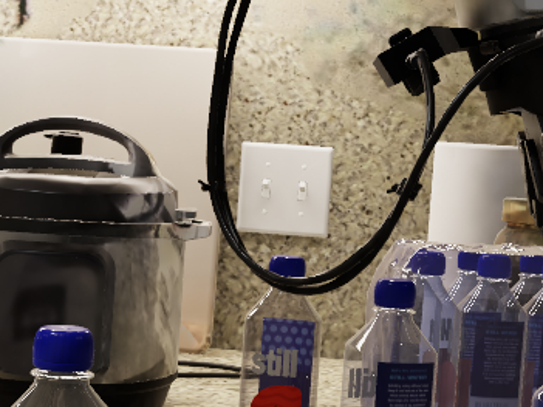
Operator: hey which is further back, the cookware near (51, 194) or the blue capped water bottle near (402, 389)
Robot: The cookware.
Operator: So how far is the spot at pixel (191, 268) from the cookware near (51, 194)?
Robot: 1.6 ft.
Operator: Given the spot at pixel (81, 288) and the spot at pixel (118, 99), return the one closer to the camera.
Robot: The spot at pixel (81, 288).
